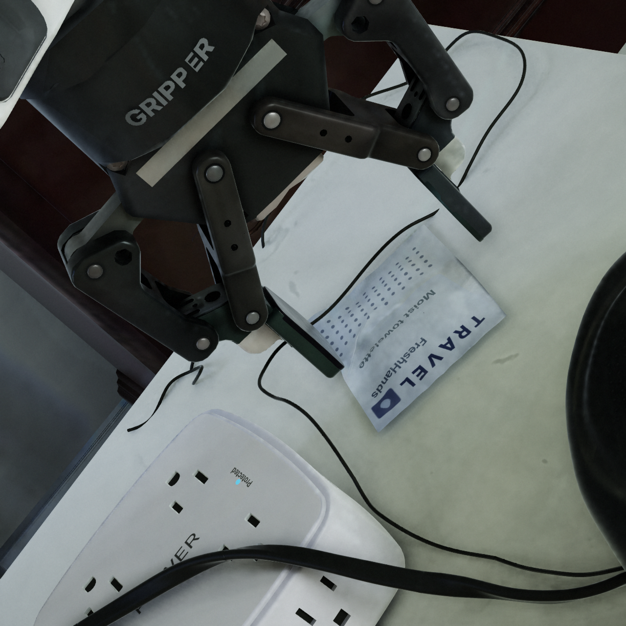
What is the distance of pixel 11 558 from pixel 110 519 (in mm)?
1312

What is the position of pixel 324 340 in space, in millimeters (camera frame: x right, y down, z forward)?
(4, 10, 579)

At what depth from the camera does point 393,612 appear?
19.67 inches

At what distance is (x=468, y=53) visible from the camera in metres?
0.661

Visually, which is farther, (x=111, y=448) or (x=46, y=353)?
(x=46, y=353)

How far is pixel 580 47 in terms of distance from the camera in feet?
4.839

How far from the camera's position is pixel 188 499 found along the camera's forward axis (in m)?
0.530

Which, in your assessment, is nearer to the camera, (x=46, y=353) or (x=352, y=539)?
(x=352, y=539)

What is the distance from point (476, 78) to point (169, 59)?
0.694ft

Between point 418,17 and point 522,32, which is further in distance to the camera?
point 522,32

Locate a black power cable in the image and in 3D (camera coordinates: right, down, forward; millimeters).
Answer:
(179,569), at (-41, 79, 494)

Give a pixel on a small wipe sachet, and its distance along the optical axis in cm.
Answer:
[378,345], 57.6 cm

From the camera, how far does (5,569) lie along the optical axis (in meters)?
1.802

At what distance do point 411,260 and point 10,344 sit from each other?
1.230m

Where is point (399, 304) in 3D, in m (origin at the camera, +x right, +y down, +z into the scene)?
(0.031, -0.003, 0.583)

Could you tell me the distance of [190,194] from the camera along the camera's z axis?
1.696ft

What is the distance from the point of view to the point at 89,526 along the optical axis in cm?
63.6

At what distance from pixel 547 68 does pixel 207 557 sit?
24.6 cm

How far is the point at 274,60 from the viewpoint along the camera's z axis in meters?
0.503
